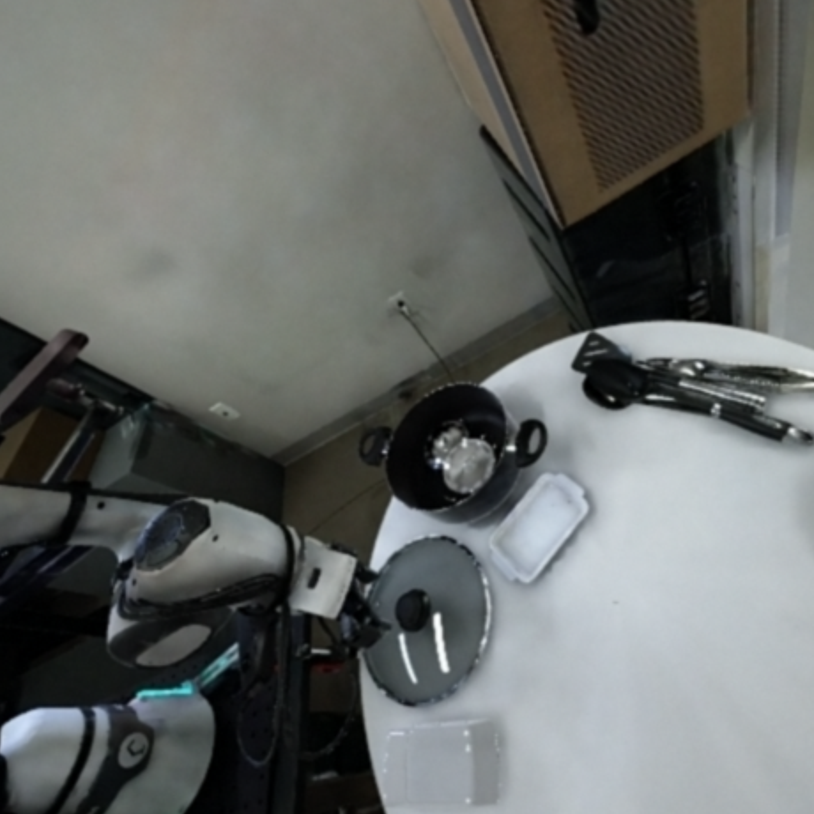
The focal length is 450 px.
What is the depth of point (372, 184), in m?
1.42
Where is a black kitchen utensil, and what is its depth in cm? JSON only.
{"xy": [607, 370], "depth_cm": 80.1}
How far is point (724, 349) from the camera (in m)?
0.75
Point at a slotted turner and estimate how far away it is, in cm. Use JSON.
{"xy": [673, 381], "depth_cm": 74.0}
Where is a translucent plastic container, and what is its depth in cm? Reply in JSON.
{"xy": [446, 768], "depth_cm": 55.7}
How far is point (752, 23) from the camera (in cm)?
65.7
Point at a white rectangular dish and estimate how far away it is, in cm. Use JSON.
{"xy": [522, 554], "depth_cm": 72.1}
